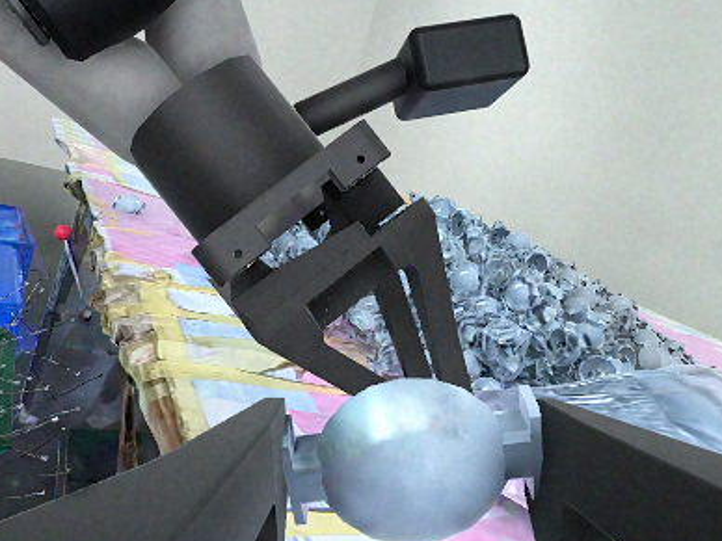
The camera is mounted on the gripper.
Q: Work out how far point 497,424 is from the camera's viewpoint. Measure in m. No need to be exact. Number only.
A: 0.08
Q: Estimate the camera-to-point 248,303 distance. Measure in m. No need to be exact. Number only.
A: 0.20
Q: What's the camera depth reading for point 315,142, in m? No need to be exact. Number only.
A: 0.23
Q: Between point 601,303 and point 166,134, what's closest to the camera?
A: point 166,134
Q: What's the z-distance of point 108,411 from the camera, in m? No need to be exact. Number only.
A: 1.72
